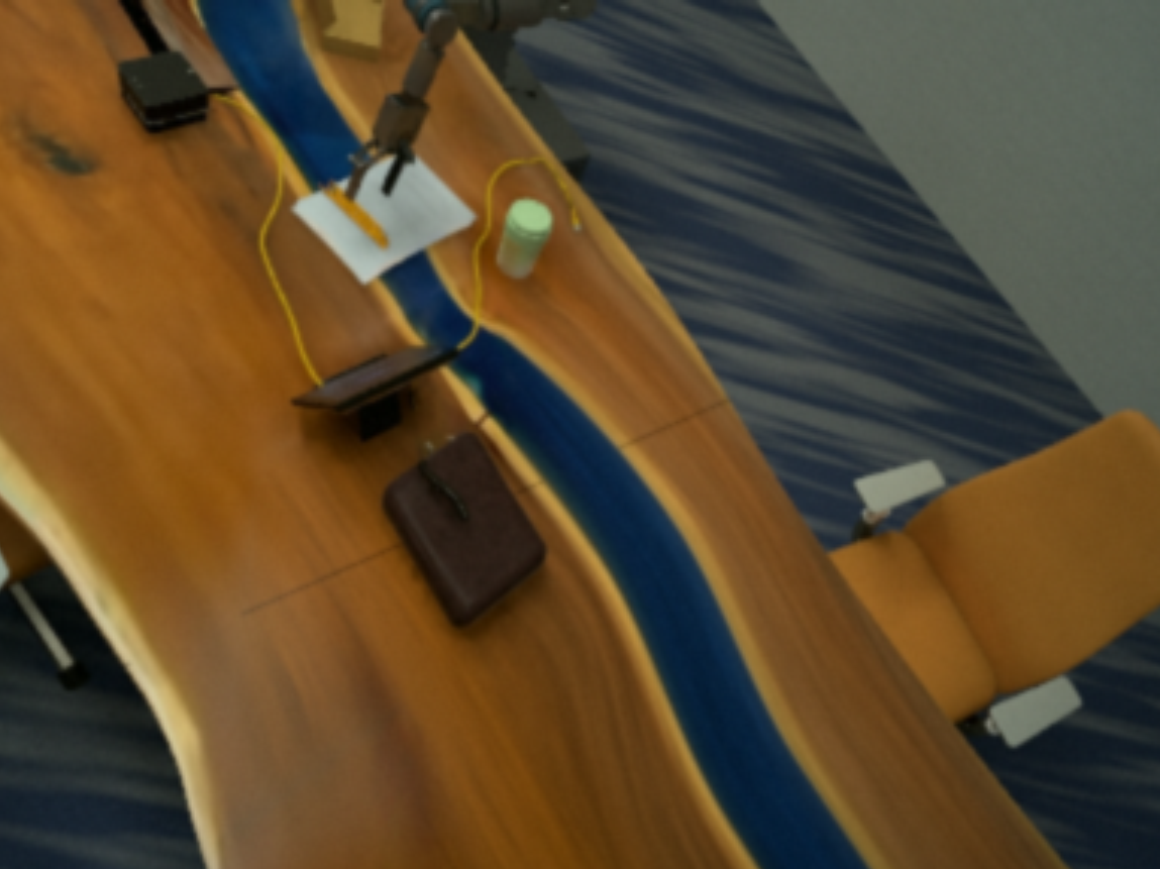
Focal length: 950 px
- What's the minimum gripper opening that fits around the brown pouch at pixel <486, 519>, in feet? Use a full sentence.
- The width across the brown pouch at pixel <486, 519> works out to 0.7 feet.
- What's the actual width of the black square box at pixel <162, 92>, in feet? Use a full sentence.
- Measured across, the black square box at pixel <162, 92> comes to 0.5 feet.
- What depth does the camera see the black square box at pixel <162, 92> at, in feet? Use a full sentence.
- In camera coordinates, the black square box at pixel <162, 92> has a depth of 5.8 feet.
